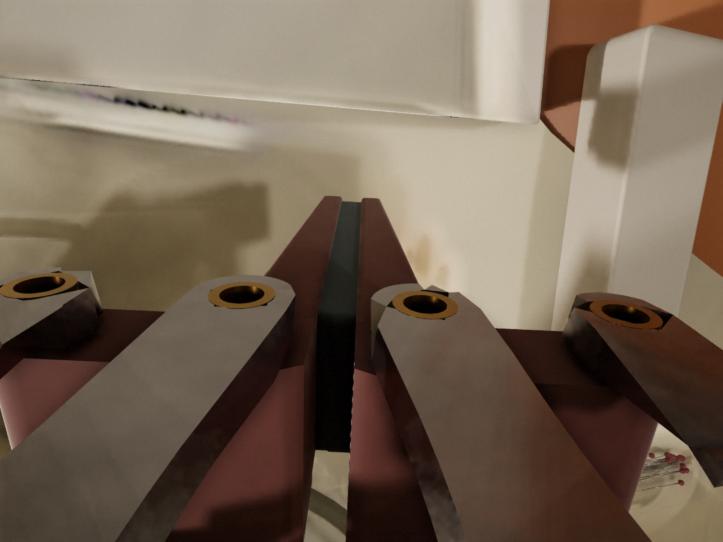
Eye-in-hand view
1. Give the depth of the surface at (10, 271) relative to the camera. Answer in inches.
7.4
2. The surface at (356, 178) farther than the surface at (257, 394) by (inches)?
5.9
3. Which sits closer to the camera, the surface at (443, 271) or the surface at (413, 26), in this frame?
surface at (413, 26)
